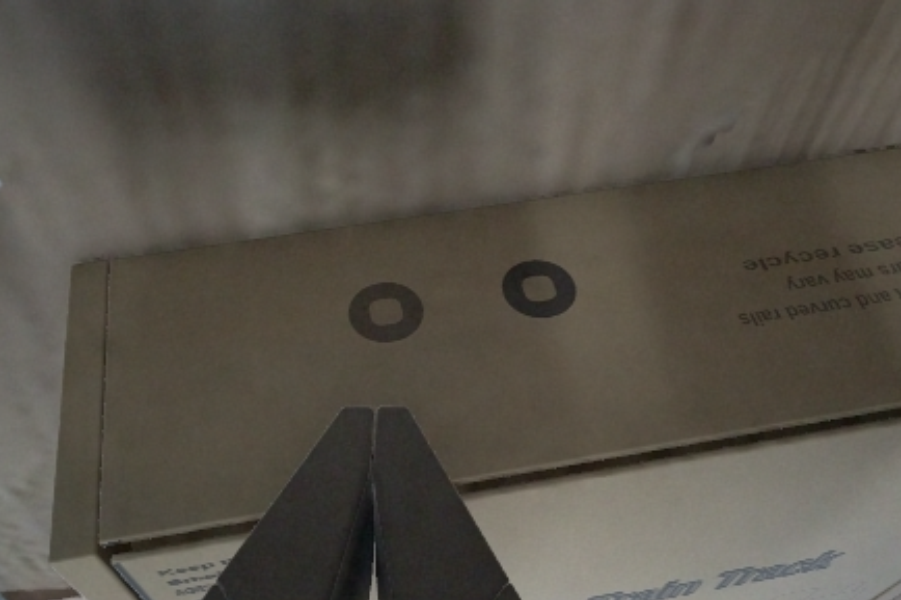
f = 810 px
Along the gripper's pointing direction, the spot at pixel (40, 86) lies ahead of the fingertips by 4.8 centimetres.
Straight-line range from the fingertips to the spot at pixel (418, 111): 6.7 centimetres.
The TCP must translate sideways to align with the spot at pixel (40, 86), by 5.4 centimetres to the left.
